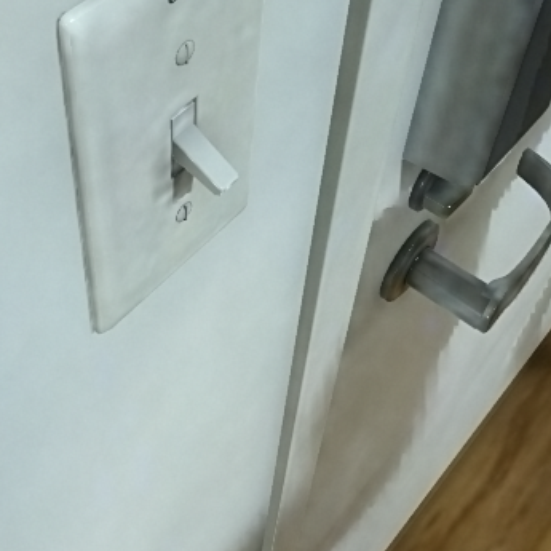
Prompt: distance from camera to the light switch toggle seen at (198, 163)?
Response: 262 millimetres

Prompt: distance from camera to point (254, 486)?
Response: 563 millimetres

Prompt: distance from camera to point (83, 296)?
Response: 280 millimetres

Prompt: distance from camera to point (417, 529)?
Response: 1448 millimetres

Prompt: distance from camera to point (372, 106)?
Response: 358 millimetres

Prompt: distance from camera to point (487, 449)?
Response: 1530 millimetres

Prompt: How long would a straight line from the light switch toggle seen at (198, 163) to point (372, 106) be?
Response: 114 millimetres

